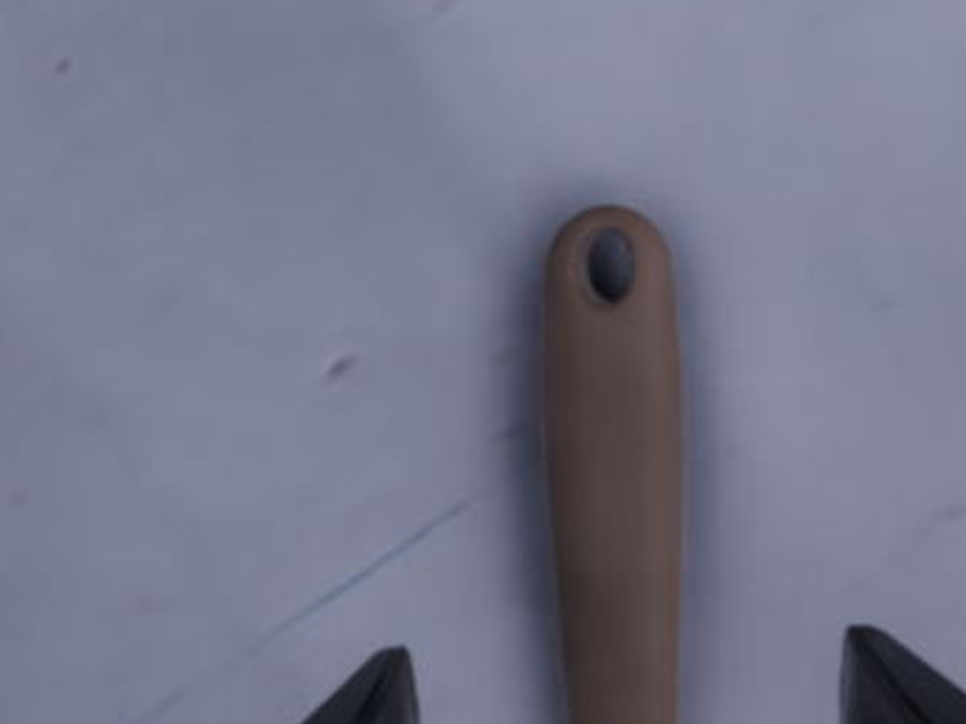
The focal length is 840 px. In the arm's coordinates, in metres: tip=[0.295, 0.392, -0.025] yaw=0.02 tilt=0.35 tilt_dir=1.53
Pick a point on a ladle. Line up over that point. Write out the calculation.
Ladle: at (599, 548)
Going straight down, the gripper lands at: (610, 576)
Gap right in the picture ≈ -0.002 m
Gap up in the picture ≈ 0.004 m
Picture right, in the arm's axes = (cos(yaw), sin(yaw)) = (cos(0.02), sin(0.02)) = (1.000, 0.020)
Picture up, in the arm's axes = (-sin(yaw), cos(yaw)) = (-0.020, 1.000)
Move = gap right × picture right + gap up × picture up = -0.002 × (1.000, 0.020) + 0.004 × (-0.020, 1.000) = (-0.002, 0.004) m
Goal = tip + move = (0.295, 0.392) + (-0.002, 0.004) = (0.293, 0.396) m
Distance to move = √((-0.002)² + 0.004²) = 0.004 m
Already lined up (within 0.02 m)? 0.004 < 0.02, so yes
